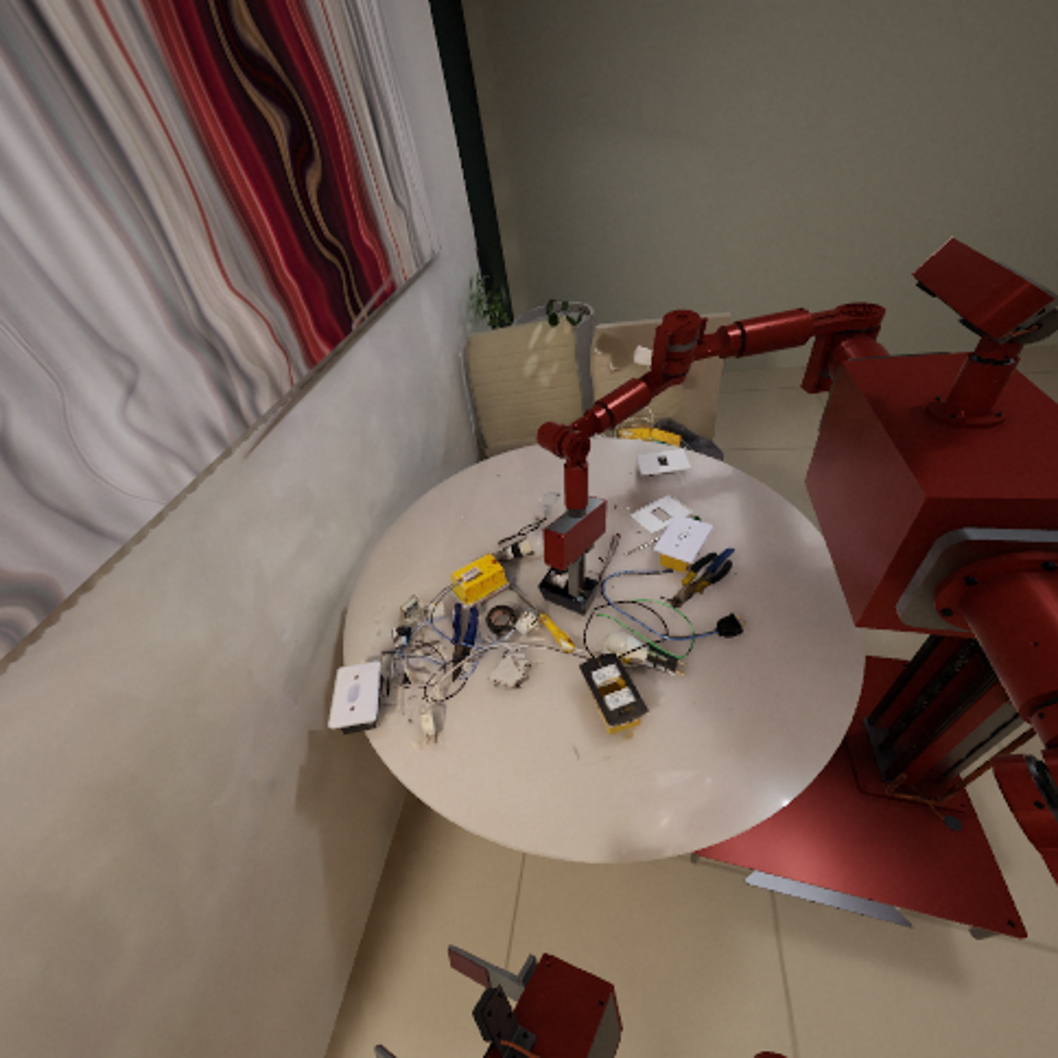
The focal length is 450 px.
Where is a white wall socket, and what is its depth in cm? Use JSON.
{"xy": [683, 543], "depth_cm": 93.8}
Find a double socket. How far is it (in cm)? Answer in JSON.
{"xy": [617, 696], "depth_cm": 73.5}
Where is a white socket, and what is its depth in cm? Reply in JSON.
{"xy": [361, 689], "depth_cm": 84.7}
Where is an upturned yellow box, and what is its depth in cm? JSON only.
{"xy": [482, 575], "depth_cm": 97.4}
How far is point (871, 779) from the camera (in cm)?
102.8
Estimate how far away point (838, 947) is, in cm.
103.4
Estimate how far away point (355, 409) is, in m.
1.201
